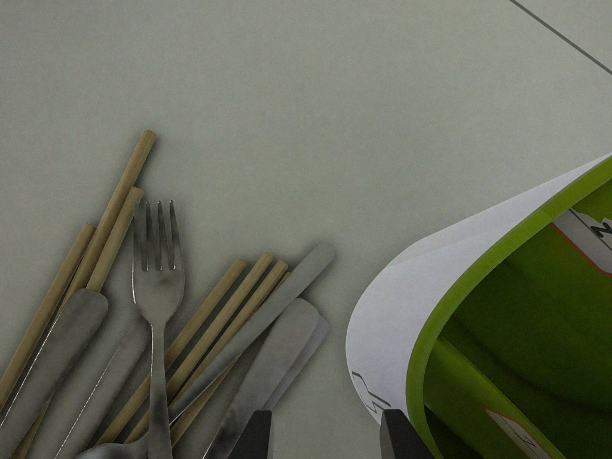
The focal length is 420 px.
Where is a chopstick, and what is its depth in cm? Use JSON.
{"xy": [125, 217], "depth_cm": 21.2}
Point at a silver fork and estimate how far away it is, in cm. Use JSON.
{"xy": [148, 295], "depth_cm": 20.5}
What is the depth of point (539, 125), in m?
0.267
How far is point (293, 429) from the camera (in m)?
0.210
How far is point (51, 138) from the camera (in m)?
0.220
